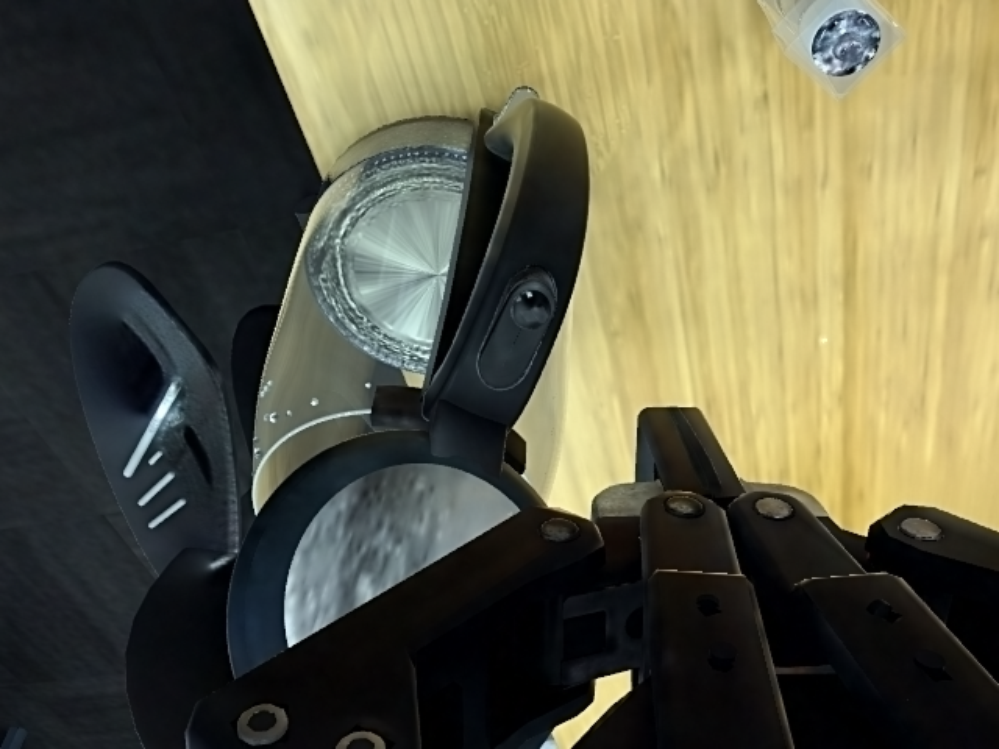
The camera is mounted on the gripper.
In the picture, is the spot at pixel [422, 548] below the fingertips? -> Yes
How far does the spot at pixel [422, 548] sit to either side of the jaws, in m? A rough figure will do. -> Left: 0.06m
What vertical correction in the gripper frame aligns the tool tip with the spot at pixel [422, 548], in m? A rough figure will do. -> Down: 0.08m
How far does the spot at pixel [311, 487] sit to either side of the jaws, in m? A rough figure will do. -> Left: 0.09m
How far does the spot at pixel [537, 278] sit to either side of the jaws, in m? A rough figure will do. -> Left: 0.02m
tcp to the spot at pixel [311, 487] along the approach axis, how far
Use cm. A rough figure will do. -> Roughly 9cm
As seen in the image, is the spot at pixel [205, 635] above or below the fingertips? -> Below
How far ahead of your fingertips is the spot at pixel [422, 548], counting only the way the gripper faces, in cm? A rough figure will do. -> Roughly 9cm
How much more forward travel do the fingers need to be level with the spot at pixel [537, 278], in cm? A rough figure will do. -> Roughly 14cm
